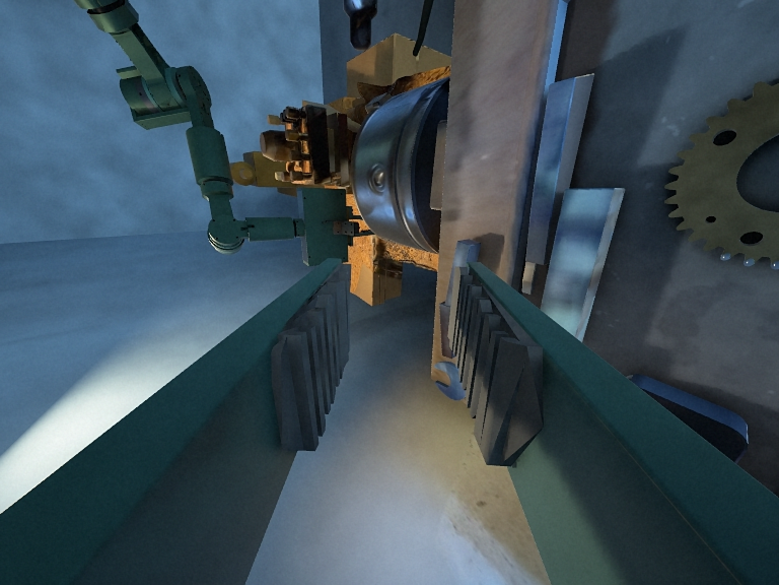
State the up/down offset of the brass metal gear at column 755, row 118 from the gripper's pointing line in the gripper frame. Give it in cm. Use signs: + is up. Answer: 5.8
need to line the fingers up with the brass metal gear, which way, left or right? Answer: right
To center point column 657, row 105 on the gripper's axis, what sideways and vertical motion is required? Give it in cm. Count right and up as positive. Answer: (12.8, 7.0)
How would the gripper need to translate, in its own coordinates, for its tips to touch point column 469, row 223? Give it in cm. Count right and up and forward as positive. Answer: (5.9, 0.2, 16.8)
